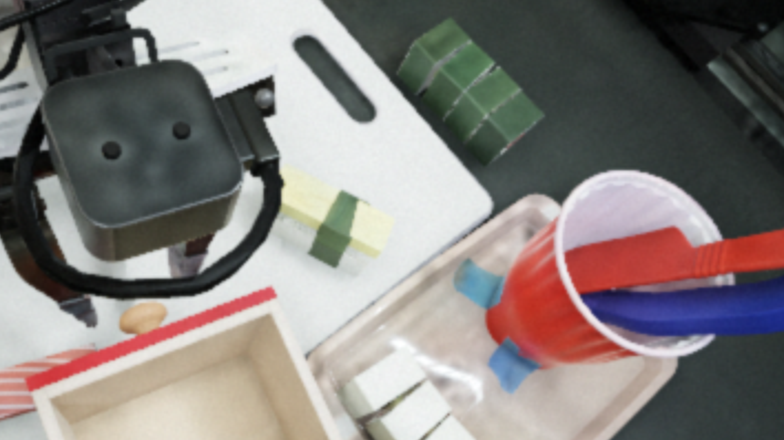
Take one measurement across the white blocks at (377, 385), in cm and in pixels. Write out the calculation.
True size ≈ 4.9 cm
Edges: (346, 406), (416, 360)
Size in the image = √((416 − 346)² + (406 − 360)²) = 84 px
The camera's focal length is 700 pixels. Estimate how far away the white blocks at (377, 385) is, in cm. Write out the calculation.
Distance = focal length × true size / size in the image = 700 × 4.9 / 84 = 40.8 cm
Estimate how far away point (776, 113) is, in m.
0.562
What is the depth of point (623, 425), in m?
0.448
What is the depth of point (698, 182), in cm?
52.3
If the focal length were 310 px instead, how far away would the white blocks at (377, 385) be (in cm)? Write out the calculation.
Distance = focal length × true size / size in the image = 310 × 4.9 / 84 = 18.1 cm
